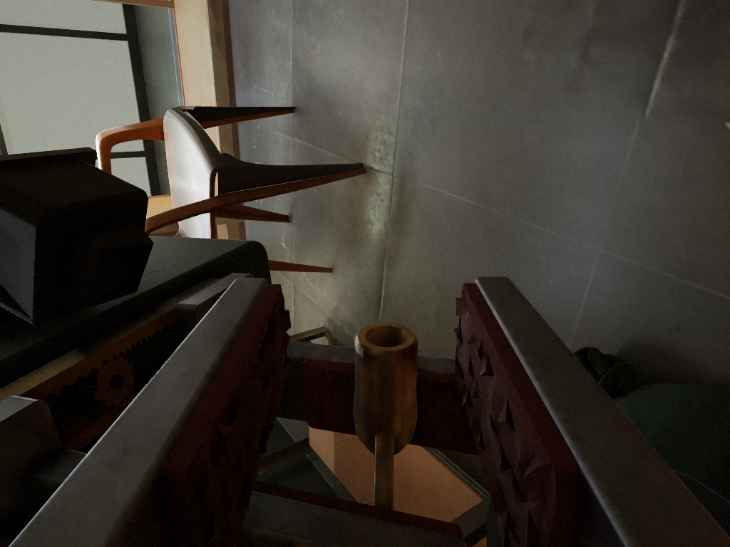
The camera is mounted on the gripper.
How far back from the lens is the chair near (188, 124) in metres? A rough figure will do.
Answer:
1.22 metres.
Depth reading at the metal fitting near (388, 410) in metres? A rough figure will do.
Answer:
0.07 metres.
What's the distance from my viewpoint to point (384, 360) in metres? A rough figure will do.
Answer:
0.07 metres.
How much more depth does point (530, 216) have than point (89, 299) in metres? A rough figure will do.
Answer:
0.79 metres.
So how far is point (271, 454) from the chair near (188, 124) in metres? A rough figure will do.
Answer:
1.17 metres.
